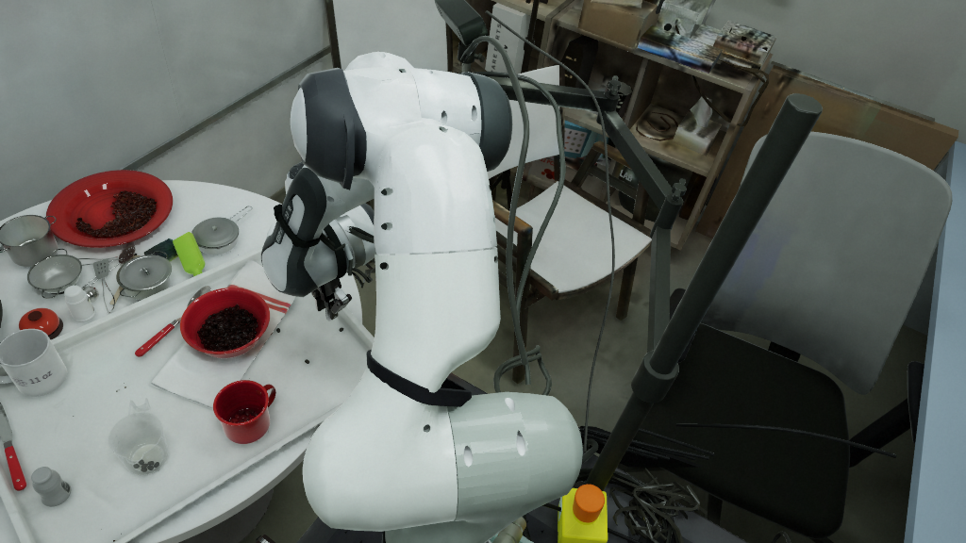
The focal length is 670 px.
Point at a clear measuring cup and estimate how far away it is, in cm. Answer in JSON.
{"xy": [135, 442], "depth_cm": 115.7}
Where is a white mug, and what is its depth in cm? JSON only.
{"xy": [41, 360], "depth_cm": 115.9}
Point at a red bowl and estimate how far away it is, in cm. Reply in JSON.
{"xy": [199, 313], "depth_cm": 132.6}
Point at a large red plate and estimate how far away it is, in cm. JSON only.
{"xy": [74, 205], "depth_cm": 153.5}
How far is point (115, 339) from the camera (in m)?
1.31
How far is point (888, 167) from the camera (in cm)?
147.5
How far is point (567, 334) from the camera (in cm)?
239.0
